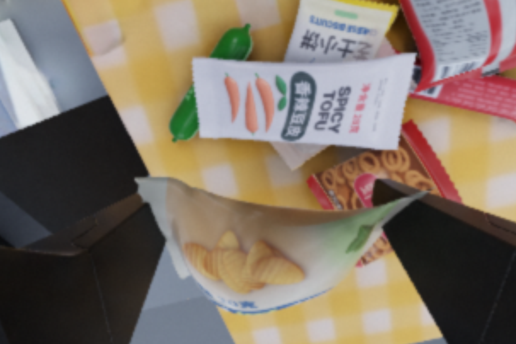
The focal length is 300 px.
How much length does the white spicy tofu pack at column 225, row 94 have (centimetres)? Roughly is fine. 13
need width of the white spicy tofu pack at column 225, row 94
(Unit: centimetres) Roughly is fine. 5
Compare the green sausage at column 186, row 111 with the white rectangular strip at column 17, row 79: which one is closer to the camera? green sausage
